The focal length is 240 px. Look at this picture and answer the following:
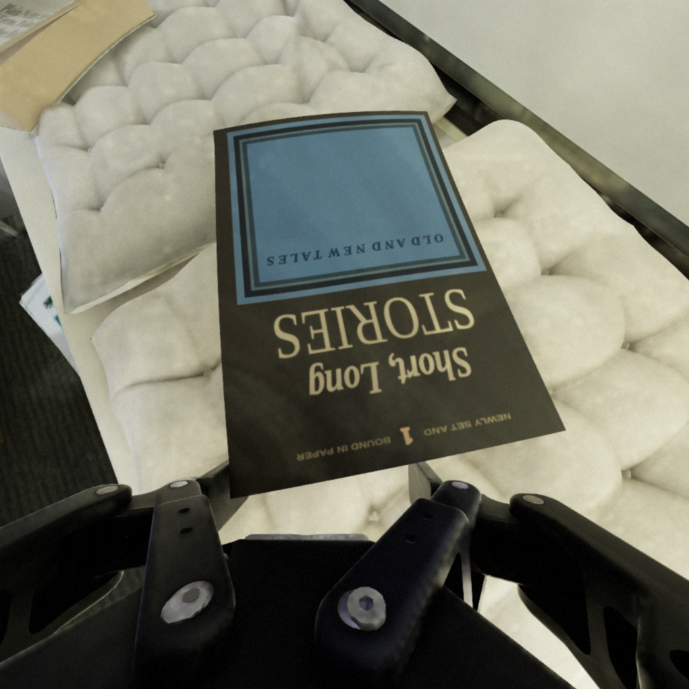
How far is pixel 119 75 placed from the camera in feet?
0.865

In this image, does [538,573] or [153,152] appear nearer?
[538,573]

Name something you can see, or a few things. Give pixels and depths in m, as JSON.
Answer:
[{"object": "book", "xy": [334, 210], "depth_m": 0.142}]

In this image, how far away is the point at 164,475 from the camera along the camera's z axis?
135 mm

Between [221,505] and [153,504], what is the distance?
26 millimetres

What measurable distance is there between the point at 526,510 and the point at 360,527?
0.098 m

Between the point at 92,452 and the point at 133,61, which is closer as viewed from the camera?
the point at 133,61

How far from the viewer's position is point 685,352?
0.157m

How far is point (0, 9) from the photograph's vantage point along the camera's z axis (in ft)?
0.832

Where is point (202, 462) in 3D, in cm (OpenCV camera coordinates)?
(-8.3, 6.9, 14.1)

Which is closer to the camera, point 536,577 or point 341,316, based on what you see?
point 536,577

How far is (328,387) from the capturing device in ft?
0.360

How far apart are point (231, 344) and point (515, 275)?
194 millimetres

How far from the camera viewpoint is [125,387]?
167 mm

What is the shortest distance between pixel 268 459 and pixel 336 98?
313 mm

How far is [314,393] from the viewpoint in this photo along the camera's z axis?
109 millimetres

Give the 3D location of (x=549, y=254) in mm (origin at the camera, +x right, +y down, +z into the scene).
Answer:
(158, -70, 189)

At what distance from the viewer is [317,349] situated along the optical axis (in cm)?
11.6
